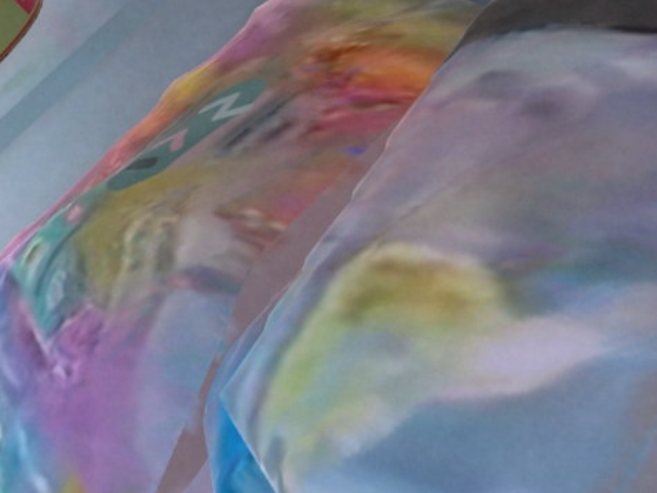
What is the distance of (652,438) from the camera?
0.575 feet

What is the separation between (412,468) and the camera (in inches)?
7.68

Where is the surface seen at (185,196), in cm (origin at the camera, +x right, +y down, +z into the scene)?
(-4.6, -1.6, 34.4)

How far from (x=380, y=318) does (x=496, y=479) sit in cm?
4.9

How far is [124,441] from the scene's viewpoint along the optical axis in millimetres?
292

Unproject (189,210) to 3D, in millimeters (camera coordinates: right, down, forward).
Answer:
(-44, -12, 337)

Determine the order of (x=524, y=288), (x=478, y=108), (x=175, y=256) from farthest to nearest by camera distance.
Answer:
(x=175, y=256) → (x=478, y=108) → (x=524, y=288)

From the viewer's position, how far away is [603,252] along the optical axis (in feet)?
0.64

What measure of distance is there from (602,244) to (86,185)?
272 millimetres

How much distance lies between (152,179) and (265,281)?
0.255 ft

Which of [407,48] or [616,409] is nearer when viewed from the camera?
[616,409]

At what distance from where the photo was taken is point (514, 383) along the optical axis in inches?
7.54

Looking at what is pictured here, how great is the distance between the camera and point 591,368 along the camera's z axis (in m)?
0.18

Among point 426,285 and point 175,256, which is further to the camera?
point 175,256

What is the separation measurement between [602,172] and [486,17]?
7.9 cm

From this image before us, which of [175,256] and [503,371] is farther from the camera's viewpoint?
[175,256]

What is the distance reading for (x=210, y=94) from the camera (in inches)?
15.62

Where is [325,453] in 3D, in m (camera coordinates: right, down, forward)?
(-0.001, 0.040, 0.208)

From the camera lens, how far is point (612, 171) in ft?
0.68

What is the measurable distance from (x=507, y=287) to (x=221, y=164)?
16.4cm

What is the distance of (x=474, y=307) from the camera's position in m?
0.21

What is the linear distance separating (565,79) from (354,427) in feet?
0.29

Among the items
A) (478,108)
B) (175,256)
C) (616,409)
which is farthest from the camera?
(175,256)
